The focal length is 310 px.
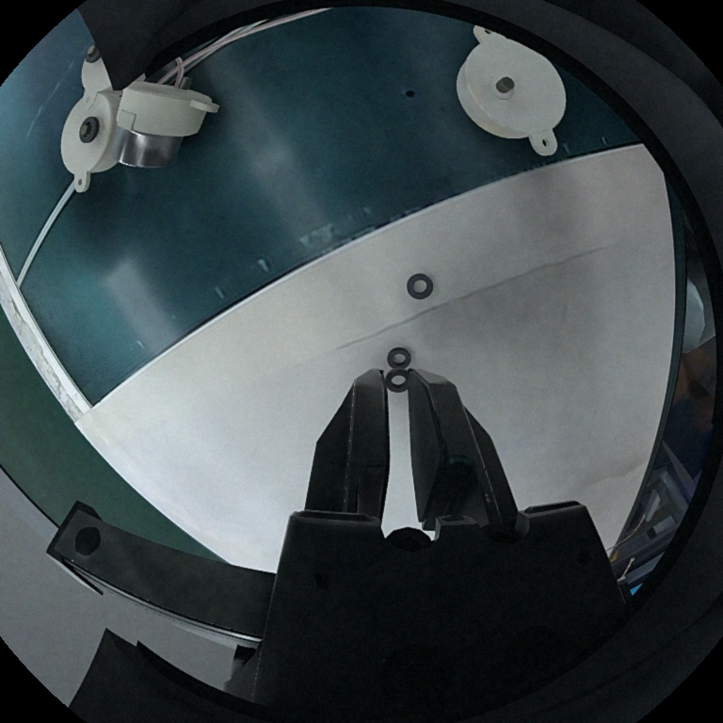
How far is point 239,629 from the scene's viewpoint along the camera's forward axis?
2.3cm

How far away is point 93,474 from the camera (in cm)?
20.1

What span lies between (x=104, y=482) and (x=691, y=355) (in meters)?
1.931

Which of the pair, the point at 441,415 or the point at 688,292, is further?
the point at 688,292

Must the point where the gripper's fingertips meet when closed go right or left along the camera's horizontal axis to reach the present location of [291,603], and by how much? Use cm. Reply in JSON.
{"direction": "left", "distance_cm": 1.9}

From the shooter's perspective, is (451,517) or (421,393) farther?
(421,393)

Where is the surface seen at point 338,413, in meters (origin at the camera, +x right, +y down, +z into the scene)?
(-0.006, 0.013, 0.078)

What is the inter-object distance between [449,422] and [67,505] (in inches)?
19.77

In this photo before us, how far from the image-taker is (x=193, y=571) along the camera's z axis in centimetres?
2.8

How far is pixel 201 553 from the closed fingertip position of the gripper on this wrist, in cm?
29.7

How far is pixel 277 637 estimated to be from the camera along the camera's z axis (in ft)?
0.058

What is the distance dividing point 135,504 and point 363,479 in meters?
0.284

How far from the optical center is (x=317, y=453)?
2.62 inches

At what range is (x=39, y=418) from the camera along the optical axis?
6.78 inches

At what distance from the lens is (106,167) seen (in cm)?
7.0

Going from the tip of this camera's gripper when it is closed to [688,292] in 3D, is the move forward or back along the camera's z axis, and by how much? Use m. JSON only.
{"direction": "forward", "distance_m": 0.032}

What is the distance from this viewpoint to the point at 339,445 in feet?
0.225

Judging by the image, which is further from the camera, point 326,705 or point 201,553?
point 201,553

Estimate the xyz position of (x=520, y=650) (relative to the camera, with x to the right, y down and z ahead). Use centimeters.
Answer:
(1.4, 2.6, 1.7)

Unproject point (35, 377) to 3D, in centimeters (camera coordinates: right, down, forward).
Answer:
(-25.3, 1.2, 14.8)

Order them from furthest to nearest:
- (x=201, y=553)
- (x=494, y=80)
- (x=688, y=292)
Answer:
(x=201, y=553), (x=688, y=292), (x=494, y=80)

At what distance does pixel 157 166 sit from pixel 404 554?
0.373 ft

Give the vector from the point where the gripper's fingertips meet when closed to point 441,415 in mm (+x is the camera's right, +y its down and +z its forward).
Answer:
(5, 7, -43)

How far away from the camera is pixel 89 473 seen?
0.659 ft

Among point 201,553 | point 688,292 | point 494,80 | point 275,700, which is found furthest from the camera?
point 201,553
